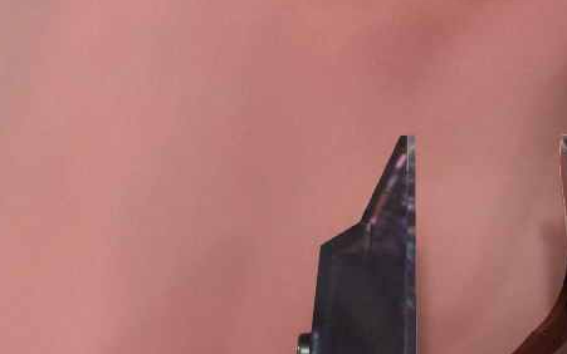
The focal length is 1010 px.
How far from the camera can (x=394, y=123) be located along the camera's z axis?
223 millimetres

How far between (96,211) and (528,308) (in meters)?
0.128

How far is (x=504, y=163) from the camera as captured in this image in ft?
0.660

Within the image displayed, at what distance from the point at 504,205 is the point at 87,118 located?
13.7cm

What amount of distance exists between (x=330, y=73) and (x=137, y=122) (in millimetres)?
62

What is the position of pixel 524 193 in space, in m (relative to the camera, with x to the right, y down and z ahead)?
(0.048, 0.004, 0.196)

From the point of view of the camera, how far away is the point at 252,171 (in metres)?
0.244

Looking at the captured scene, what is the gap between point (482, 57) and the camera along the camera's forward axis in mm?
214

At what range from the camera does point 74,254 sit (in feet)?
0.890

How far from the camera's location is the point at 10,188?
29.9 centimetres

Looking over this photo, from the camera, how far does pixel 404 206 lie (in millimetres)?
140

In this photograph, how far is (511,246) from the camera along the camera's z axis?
194 mm

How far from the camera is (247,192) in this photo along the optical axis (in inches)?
9.53

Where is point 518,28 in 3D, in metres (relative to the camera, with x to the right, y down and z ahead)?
(0.050, -0.032, 0.211)

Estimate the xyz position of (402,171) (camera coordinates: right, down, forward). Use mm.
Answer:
(18, -1, 149)
